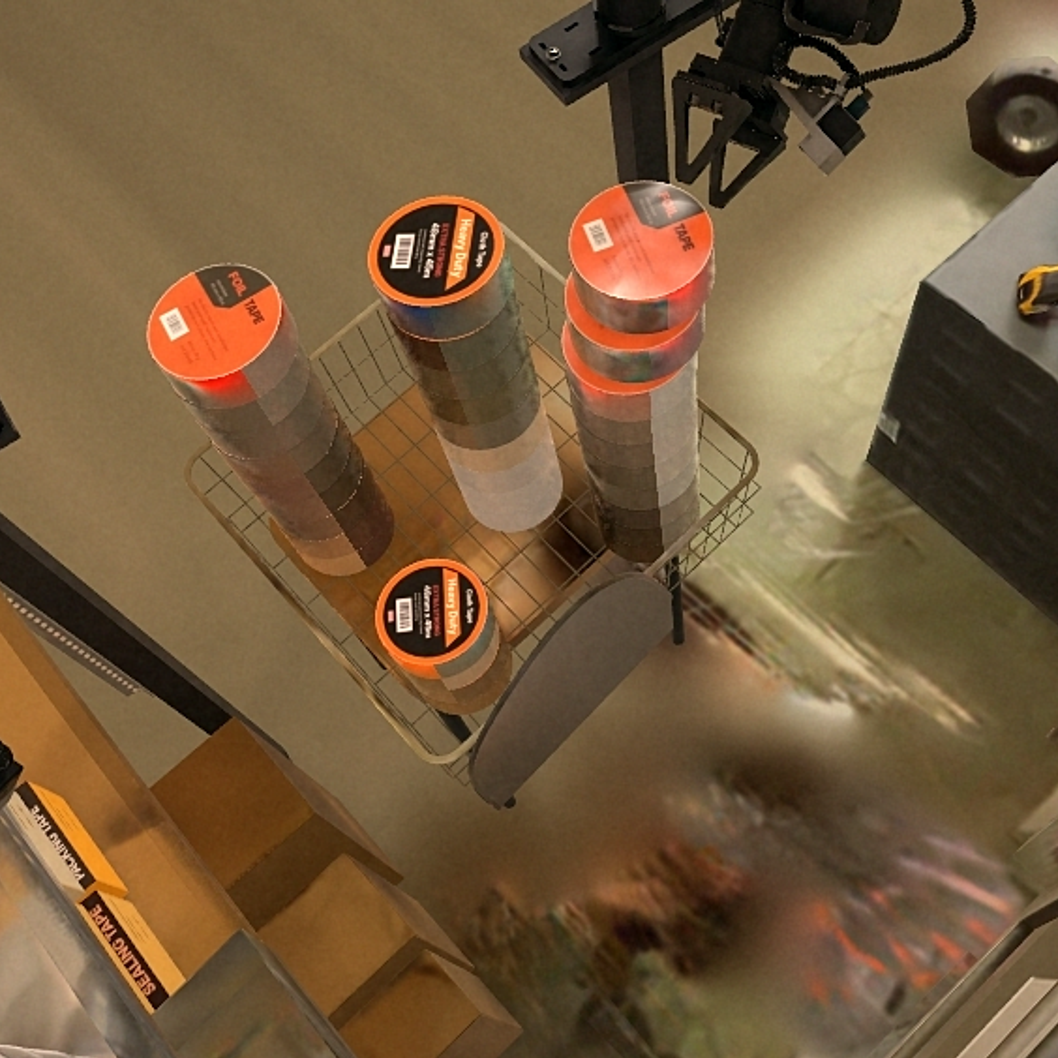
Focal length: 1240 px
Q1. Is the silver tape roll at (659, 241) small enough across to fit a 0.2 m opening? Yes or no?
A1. Yes.

